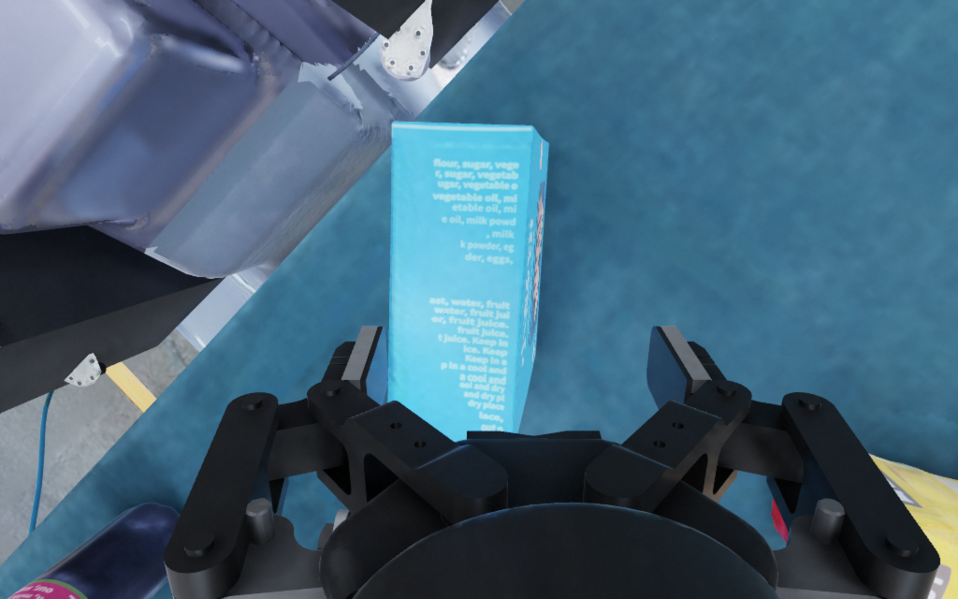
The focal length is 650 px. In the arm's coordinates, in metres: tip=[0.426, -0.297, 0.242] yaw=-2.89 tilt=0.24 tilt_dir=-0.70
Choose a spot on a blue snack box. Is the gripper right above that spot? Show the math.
Blue snack box: at (486, 299)
Going straight down, the gripper lands at: (544, 258)
Gap right in the image: about -0.016 m
Gap up in the image: about 0.005 m (measured in the arm's xy plane; from this camera angle, the point appears below the landing spot)
Image right, in the arm's axes = (cos(yaw), sin(yaw)) = (cos(-2.89), sin(-2.89)) = (-0.969, -0.249)
Image up, in the arm's axes = (-sin(yaw), cos(yaw)) = (0.249, -0.969)
Move = gap right * image right + gap up * image up = -0.016 * (-0.969, -0.249) + 0.005 * (0.249, -0.969) = (0.017, -0.001) m
New position = tip + move = (0.426, -0.297) + (0.017, -0.001) = (0.443, -0.298) m
Distance to move = sqrt(0.017^2 + (-0.001)^2) = 0.017 m
Lined up (within 0.02 m)? 0.017 < 0.02, so yes
